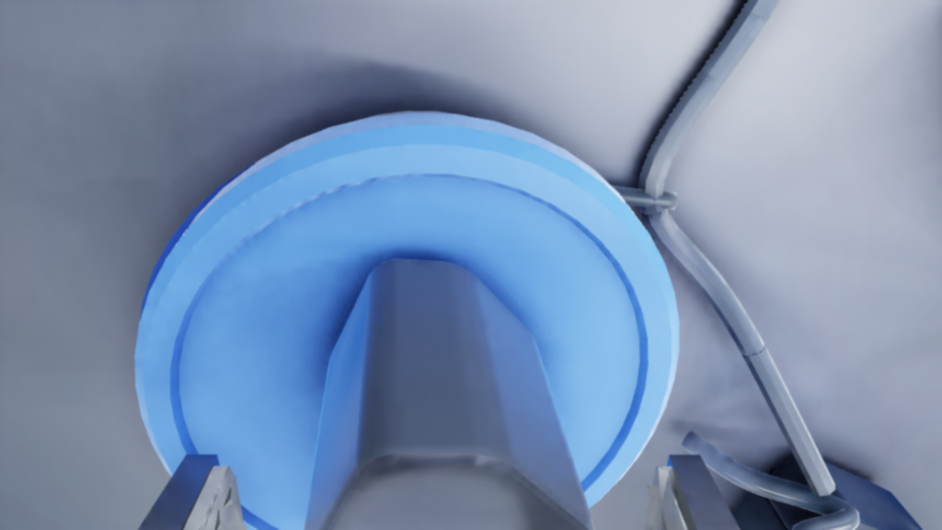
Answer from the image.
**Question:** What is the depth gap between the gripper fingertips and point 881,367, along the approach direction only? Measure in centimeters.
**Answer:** ~6.7 centimeters

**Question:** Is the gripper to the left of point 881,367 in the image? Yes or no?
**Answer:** yes

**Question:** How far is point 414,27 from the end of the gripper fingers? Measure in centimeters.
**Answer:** ~7.8 centimeters

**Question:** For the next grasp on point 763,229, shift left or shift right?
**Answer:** right

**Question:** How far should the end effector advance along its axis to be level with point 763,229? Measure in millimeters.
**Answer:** ~61 millimeters

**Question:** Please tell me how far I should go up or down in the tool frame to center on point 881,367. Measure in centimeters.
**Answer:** down: 2.5 centimeters

